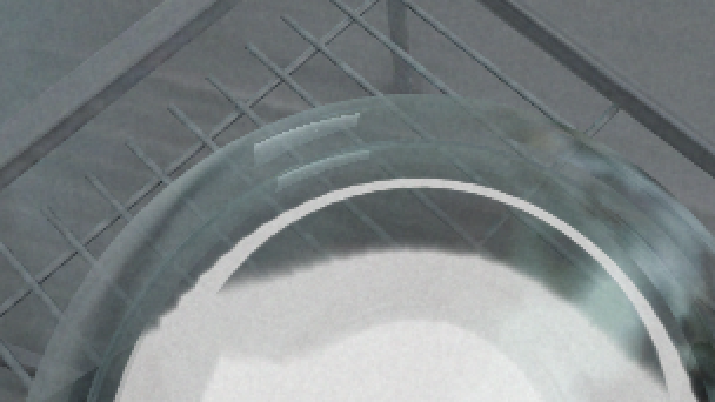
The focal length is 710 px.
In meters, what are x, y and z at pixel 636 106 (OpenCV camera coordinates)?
(0.093, -0.031, 0.226)

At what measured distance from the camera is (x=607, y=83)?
0.23 metres

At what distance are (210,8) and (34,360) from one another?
17.1 cm

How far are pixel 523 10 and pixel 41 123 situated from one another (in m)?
0.16

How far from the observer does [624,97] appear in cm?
22.8

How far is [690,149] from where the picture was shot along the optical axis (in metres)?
0.22

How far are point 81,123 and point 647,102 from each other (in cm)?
17.8

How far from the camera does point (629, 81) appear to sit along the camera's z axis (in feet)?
0.73

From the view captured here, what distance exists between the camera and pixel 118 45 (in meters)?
0.23

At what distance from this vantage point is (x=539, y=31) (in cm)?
23.9

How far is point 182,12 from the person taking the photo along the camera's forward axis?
232 mm

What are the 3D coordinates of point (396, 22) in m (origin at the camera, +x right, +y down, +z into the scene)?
(0.019, -0.086, 0.337)

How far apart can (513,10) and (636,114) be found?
56mm

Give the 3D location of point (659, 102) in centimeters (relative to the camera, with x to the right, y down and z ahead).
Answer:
(9.8, -3.2, 21.9)

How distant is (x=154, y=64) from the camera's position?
23.3 cm

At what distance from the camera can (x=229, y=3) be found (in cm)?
23.8

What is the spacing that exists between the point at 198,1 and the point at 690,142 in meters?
0.17

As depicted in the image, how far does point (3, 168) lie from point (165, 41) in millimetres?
59
